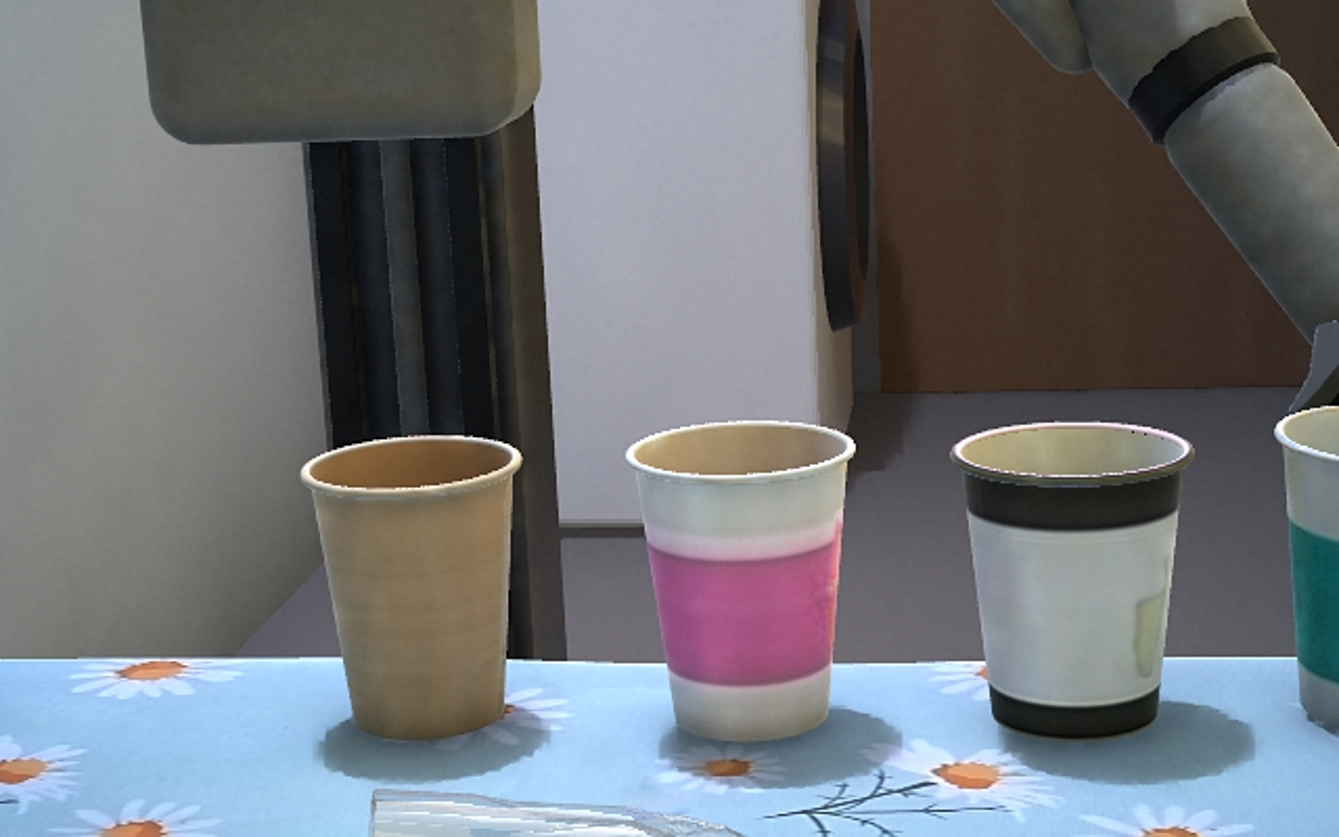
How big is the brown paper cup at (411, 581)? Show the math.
True span ~ 10.9 cm
Edge pixels: (411, 437), (411, 740)
Apparent span = 740 - 437 = 303 px
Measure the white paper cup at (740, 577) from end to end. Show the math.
True span ~ 11.2 cm
Edge pixels: (740, 422), (740, 742)
Apparent span = 742 - 422 = 320 px
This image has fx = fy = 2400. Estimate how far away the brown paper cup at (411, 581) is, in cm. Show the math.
Depth = focal length * true span / apparent span = 2400 * 10.9 / 303 = 86.3 cm
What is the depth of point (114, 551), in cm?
218.5
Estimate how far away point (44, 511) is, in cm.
203.2
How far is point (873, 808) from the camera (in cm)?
73.0
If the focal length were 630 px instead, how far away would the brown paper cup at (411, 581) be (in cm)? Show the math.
Depth = focal length * true span / apparent span = 630 * 10.9 / 303 = 22.7 cm
